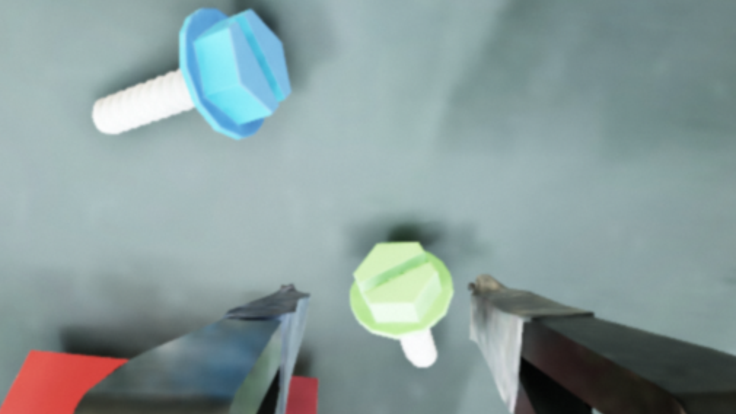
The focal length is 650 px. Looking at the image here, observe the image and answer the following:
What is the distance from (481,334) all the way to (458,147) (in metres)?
0.075

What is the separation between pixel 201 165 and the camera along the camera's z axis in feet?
0.689

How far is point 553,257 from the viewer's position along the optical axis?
23.5 centimetres

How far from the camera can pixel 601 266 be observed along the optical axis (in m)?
0.238

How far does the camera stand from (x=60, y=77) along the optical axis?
192 millimetres

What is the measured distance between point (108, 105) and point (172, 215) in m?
0.047

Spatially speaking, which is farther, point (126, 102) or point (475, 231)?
point (475, 231)

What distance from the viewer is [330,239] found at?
0.749 ft

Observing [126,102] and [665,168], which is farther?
[665,168]

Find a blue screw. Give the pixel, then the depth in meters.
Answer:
[245,56], 0.162 meters

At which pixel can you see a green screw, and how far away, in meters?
(385, 283), 0.208 meters

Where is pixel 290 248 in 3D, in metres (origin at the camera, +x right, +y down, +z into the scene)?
(-0.028, 0.015, 0.230)

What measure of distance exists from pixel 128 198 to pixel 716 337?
226 mm

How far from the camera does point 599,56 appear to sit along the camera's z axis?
0.632 ft

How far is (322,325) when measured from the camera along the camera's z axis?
253 mm

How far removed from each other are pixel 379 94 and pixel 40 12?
99mm

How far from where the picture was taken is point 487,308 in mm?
146

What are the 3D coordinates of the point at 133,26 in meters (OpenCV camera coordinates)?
(-0.067, -0.051, 0.184)

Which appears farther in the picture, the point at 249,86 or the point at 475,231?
the point at 475,231
